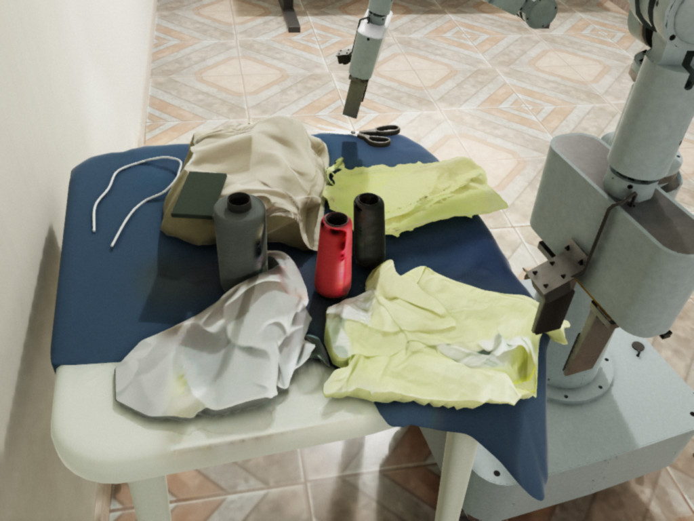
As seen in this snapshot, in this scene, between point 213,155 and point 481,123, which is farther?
point 481,123

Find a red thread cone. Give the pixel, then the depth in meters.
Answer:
[336,268], 0.912 meters

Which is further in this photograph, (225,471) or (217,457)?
(225,471)

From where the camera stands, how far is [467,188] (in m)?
1.185

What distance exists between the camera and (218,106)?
9.733ft

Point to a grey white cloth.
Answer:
(248, 368)

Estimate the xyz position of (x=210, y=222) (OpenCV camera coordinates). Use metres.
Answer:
(-0.211, -0.058, 0.965)

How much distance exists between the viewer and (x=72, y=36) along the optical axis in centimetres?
153.9

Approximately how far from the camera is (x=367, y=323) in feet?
2.945

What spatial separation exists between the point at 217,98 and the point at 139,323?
2.319 metres

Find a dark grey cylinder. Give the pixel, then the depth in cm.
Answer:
[235, 210], 85.8 cm

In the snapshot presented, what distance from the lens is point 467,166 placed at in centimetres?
124.2

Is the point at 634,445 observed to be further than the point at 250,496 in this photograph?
No

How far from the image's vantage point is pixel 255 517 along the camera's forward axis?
1.461 metres

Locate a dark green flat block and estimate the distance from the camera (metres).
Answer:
(207, 185), 0.991 metres

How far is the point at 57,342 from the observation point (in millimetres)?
867

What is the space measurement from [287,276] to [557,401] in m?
0.714

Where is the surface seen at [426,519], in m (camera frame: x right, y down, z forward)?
(0.188, 0.612, 1.481)

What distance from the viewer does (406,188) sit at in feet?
3.830

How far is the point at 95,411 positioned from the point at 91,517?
69.4cm

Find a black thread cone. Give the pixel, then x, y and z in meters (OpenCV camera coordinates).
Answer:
(368, 206), at (0.032, -0.081, 0.945)

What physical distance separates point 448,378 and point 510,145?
219.4cm

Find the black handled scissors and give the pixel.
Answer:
[383, 142]
